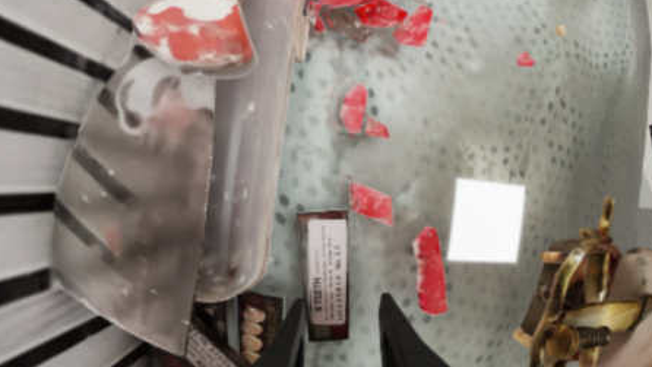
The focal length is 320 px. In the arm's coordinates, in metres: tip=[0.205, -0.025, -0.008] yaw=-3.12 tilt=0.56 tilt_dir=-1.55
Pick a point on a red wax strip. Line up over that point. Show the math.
Red wax strip: pixel (433, 263)
Where the gripper would land: (341, 295)
Error right in the picture ≈ 0.043 m
Error up in the picture ≈ 0.013 m
Picture right, in the arm's axes = (cos(yaw), sin(yaw)) = (cos(-3.12), sin(-3.12)) = (-1.000, -0.022)
Picture up, in the arm's axes = (-sin(yaw), cos(yaw)) = (0.022, -1.000)
Move = error right · picture right + error up · picture up = 0.043 · (-1.000, -0.022) + 0.013 · (0.022, -1.000) = (-0.043, -0.014) m
Goal = tip + move = (0.205, -0.025) + (-0.043, -0.014) = (0.162, -0.039) m
Distance to move = √((-0.043)² + (-0.014)²) = 0.045 m
Lined up to begin with (within 0.02 m)? 0.045 ≥ 0.02, so no
